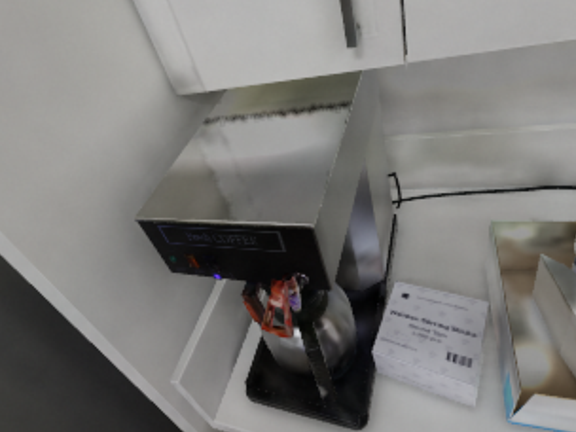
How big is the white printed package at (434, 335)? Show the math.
Physical size ≈ 16.0 cm
Edge pixels: (421, 388), (445, 292)
Size in pixels = √((445 - 421)² + (388 - 292)²) = 99 px
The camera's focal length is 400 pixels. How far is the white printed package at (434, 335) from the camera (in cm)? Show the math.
Depth = focal length · physical size / size in pixels = 400 · 16.0 / 99 = 64.6 cm
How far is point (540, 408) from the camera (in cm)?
50.9
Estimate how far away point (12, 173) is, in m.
0.400
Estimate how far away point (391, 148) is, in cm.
92.0
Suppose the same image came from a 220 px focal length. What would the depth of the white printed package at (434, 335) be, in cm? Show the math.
Depth = focal length · physical size / size in pixels = 220 · 16.0 / 99 = 35.6 cm
